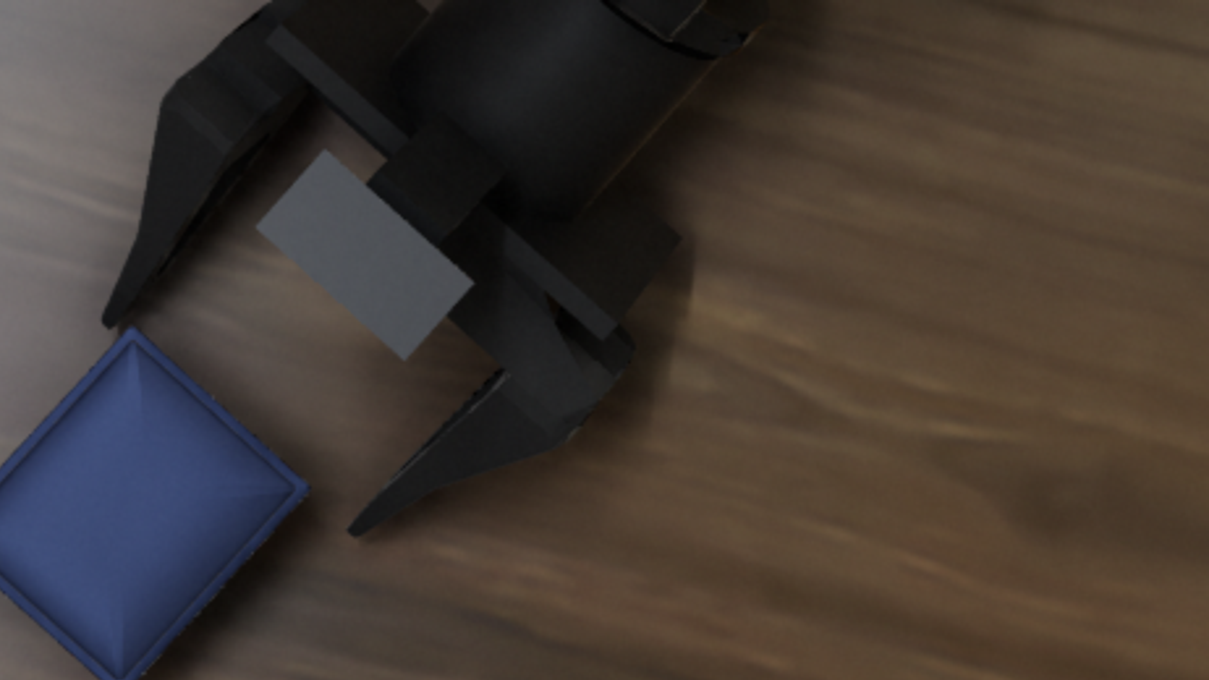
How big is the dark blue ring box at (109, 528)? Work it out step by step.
Physical size: about 6.7 cm
Opposite edges: (29, 617), (221, 405)
Size in the image = sqrt((221 - 29)^2 + (617 - 405)^2) = 286 px
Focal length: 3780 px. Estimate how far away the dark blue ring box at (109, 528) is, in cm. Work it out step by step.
Depth = focal length * physical size / size in the image = 3780 * 6.7 / 286 = 88.6 cm
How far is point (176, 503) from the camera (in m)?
0.881
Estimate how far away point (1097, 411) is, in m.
0.958
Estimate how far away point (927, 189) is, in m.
0.955
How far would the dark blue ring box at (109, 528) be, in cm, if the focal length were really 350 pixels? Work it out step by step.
Depth = focal length * physical size / size in the image = 350 * 6.7 / 286 = 8.2 cm
